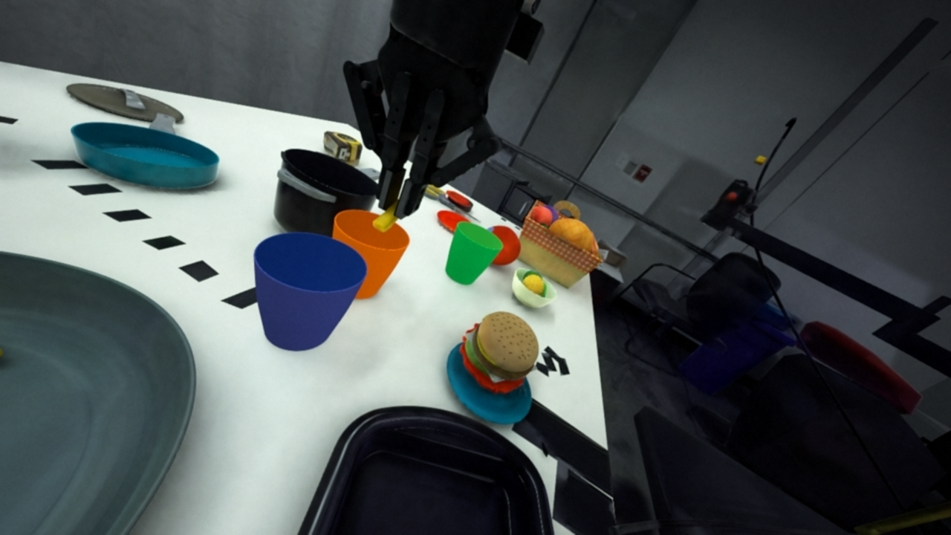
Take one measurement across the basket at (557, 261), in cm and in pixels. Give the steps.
Actual size ≈ 17.1 cm
Opposite edges: (522, 226), (594, 268)
Size in pixels = √((594 − 522)² + (268 − 226)²) = 83 px
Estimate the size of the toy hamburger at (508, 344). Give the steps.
Actual size ≈ 7.7 cm
Opposite edges: (472, 375), (529, 327)
Size in pixels = √((529 − 472)² + (375 − 327)²) = 75 px
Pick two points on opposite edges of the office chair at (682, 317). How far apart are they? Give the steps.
Actual size ≈ 98.8 cm
Opposite edges: (621, 370), (754, 258)
Size in pixels = √((754 − 621)² + (370 − 258)²) = 174 px
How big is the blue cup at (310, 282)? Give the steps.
Actual size ≈ 9.8 cm
Opposite edges: (308, 233), (314, 347)
Size in pixels = √((314 − 308)² + (347 − 233)²) = 114 px
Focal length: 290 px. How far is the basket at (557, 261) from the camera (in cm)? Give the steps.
Distance from the camera = focal length × actual size / size in pixels = 290 × 17.1 / 83 = 59.7 cm
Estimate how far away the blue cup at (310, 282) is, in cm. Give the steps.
Distance from the camera = focal length × actual size / size in pixels = 290 × 9.8 / 114 = 24.9 cm
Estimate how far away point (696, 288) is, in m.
1.544
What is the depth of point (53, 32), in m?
0.632
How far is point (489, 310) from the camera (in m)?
0.428
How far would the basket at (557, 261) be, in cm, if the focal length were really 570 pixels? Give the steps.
Distance from the camera = focal length × actual size / size in pixels = 570 × 17.1 / 83 = 117.4 cm
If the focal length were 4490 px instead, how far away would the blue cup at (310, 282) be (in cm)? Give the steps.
Distance from the camera = focal length × actual size / size in pixels = 4490 × 9.8 / 114 = 386.0 cm
